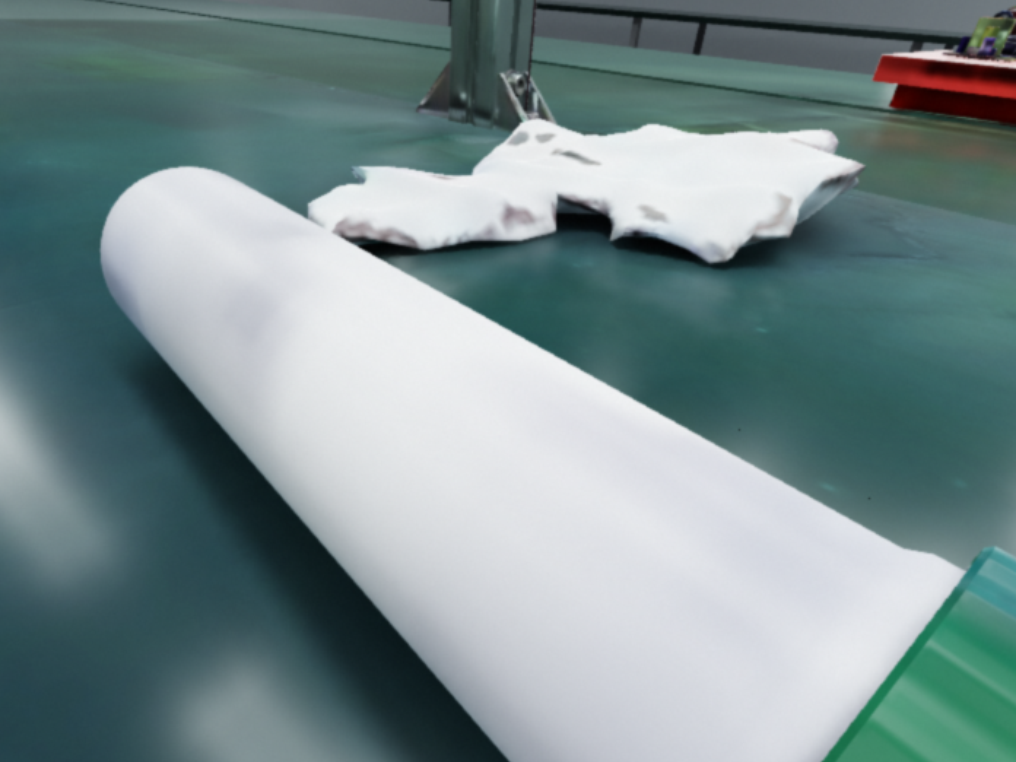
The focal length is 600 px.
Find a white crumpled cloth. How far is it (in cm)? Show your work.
Position in the image: (622, 184)
Edge pixels: (359, 181), (831, 198)
Span in the image = √((831 − 359)² + (198 − 181)²) = 472 px
Actual span ≈ 18.6 cm
Distance from the camera = focal length × actual span ÷ span in the image = 600 × 18.6 ÷ 472 = 23.6 cm
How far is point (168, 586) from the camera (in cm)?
9.7
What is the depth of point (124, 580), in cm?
9.7
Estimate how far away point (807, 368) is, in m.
0.166
